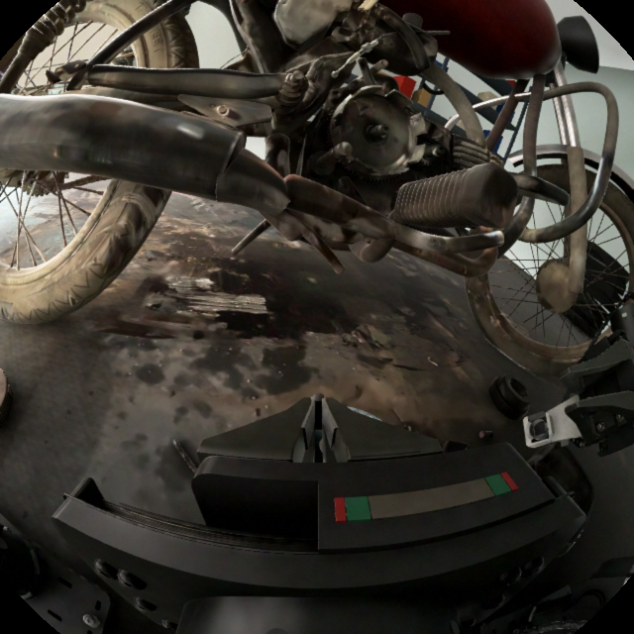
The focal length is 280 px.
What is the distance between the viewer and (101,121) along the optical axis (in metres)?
0.126

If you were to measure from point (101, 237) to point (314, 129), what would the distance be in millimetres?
290

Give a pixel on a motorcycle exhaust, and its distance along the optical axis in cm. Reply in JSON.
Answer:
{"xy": [151, 139], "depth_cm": 14.5}

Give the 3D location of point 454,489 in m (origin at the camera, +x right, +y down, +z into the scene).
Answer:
(0.024, 0.030, 0.038)

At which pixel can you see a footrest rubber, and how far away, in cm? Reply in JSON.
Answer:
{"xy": [457, 197], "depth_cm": 15.3}

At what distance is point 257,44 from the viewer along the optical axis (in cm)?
21.0

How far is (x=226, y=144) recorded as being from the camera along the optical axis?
167mm

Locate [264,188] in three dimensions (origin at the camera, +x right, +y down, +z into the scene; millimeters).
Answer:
(-40, -96, 192)

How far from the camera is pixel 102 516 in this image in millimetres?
29

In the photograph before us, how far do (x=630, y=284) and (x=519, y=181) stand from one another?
643mm

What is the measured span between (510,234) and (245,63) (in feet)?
1.435

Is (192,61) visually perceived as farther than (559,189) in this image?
Yes

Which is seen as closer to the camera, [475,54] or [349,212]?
[349,212]

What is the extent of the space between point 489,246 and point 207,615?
29.6cm

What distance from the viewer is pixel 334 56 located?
233 mm

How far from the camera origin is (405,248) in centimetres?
27.1

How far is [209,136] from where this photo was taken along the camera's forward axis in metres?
0.162

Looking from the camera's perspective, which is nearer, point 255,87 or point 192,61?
point 255,87

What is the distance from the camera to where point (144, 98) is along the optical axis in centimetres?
17.9
